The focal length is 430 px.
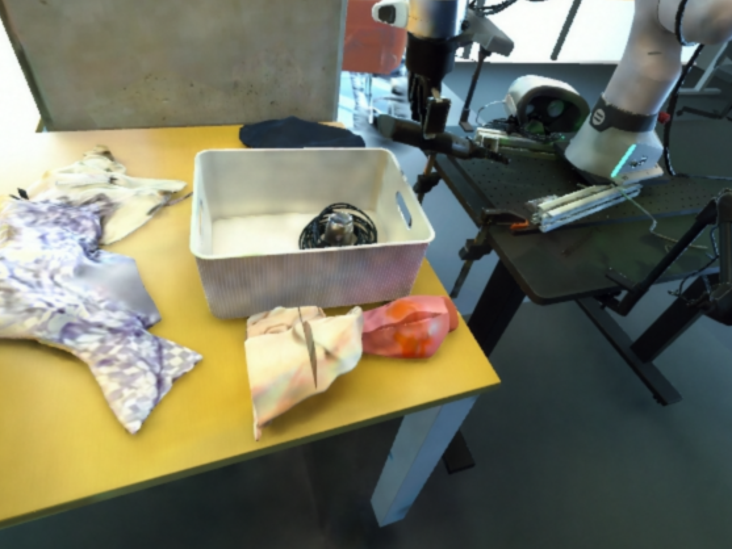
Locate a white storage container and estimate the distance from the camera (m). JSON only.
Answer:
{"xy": [241, 281], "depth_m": 0.659}

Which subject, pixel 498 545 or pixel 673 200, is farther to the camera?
pixel 498 545

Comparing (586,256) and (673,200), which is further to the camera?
(673,200)

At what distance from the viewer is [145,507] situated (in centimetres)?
121.7

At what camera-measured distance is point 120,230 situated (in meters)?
0.828

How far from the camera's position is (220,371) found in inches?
26.03

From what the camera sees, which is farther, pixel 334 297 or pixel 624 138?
pixel 624 138

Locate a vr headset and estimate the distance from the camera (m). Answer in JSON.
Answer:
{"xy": [530, 105], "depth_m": 1.039}

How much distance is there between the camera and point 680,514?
55.28 inches

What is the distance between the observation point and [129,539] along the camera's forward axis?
116.3 cm

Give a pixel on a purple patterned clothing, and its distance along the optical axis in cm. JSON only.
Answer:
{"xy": [29, 269], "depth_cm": 67.8}

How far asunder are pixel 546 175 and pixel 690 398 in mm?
1363

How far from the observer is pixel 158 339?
678 mm

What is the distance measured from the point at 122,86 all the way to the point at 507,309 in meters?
1.076

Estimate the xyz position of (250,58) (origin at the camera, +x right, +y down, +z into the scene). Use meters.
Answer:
(-0.296, -0.553, 1.073)

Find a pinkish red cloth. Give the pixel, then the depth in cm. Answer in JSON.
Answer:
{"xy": [429, 317], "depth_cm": 70.4}

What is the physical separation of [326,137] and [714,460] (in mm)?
1761

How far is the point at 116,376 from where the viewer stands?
24.31 inches

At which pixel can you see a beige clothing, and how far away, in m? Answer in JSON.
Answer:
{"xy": [107, 177], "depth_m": 0.892}

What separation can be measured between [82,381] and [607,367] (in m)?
1.843

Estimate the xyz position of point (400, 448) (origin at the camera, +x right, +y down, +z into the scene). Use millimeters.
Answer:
(77, 390, 970)

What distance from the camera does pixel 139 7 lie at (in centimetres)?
92.3

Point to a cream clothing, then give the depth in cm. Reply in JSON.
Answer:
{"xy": [298, 356], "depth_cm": 58.1}
